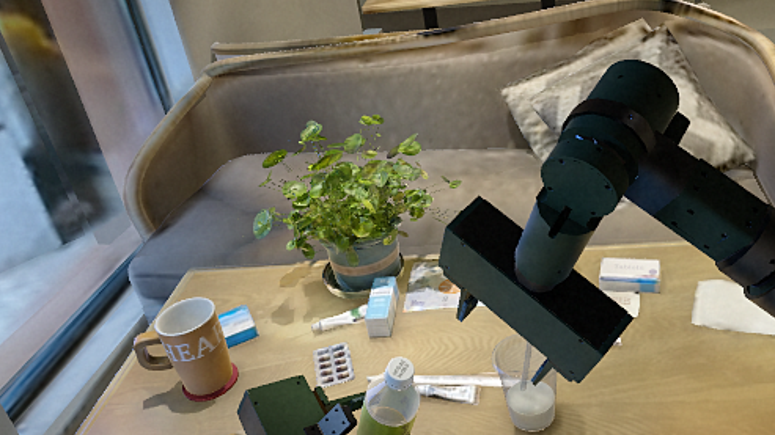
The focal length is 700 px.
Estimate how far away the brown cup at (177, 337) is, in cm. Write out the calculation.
True span ≈ 13.9 cm
Edges: (168, 307), (195, 393)
Span in the image = √((195 − 168)² + (393 − 307)²) = 90 px
Distance = focal length × true span ÷ span in the image = 700 × 13.9 ÷ 90 = 108.1 cm
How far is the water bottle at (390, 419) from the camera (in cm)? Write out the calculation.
True span ≈ 5.9 cm
Edges: (361, 413), (413, 425)
Span in the image = √((413 − 361)² + (425 − 413)²) = 53 px
Distance = focal length × true span ÷ span in the image = 700 × 5.9 ÷ 53 = 77.9 cm
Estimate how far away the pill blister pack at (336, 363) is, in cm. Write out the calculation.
True span ≈ 5.9 cm
Edges: (314, 368), (351, 361)
Span in the image = √((351 − 314)² + (368 − 361)²) = 38 px
Distance = focal length × true span ÷ span in the image = 700 × 5.9 ÷ 38 = 108.7 cm
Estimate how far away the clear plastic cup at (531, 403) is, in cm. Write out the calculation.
True span ≈ 6.3 cm
Edges: (506, 405), (554, 402)
Span in the image = √((554 − 506)² + (405 − 402)²) = 48 px
Distance = focal length × true span ÷ span in the image = 700 × 6.3 ÷ 48 = 91.9 cm
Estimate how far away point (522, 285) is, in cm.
53.7
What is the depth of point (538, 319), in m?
0.55
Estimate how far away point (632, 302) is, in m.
1.14
